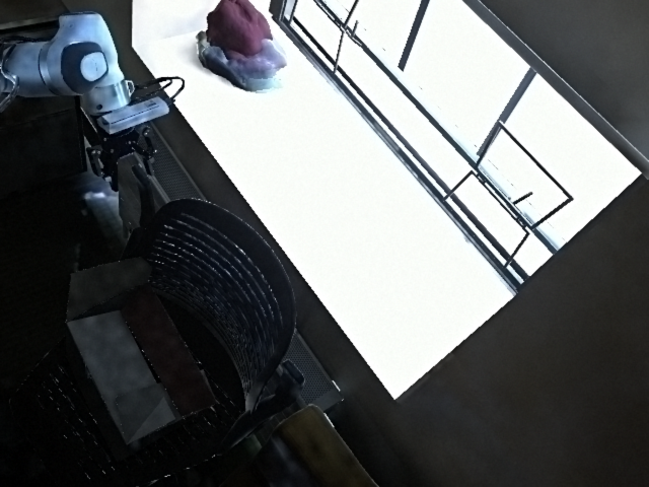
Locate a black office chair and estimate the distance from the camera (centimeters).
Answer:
(211,330), 152.6 centimeters

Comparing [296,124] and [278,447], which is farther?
[296,124]

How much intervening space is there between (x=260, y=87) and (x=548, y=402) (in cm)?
116.5

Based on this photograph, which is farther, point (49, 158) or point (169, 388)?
point (49, 158)

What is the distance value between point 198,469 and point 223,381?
17.82 inches

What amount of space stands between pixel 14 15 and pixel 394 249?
4.100 ft

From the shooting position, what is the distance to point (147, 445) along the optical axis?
136.8 centimetres

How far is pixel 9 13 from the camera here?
5.326 feet

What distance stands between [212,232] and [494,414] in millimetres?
701

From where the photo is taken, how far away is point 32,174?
209.5 cm

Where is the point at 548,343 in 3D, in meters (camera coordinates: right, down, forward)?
(0.336, 0.150, 0.867)

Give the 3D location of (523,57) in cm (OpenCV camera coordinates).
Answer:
(39.9, -37.3, 115.4)

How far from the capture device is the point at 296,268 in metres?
1.38

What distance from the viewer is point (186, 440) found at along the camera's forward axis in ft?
4.57

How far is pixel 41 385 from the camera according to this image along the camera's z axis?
4.490 feet

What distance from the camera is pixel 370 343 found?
1315 millimetres

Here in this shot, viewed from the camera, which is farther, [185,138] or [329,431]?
[185,138]

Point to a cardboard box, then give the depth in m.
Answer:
(137, 320), 1.381 m

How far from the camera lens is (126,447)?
1245mm
